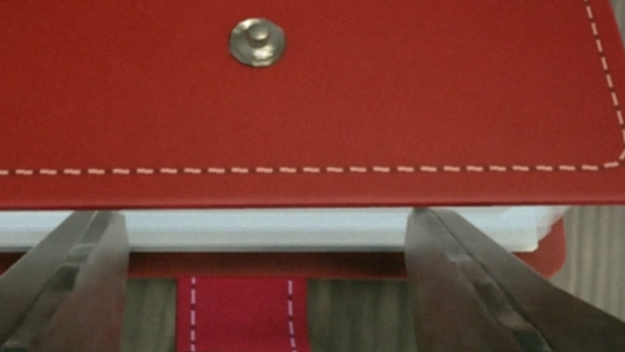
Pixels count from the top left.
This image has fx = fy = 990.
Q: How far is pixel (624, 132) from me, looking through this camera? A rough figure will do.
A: approximately 14 cm
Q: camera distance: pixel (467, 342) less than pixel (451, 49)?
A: yep
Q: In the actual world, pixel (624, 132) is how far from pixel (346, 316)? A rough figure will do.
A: approximately 5 cm
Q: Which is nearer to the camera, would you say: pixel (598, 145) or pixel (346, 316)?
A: pixel (598, 145)
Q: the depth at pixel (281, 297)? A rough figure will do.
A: approximately 16 cm
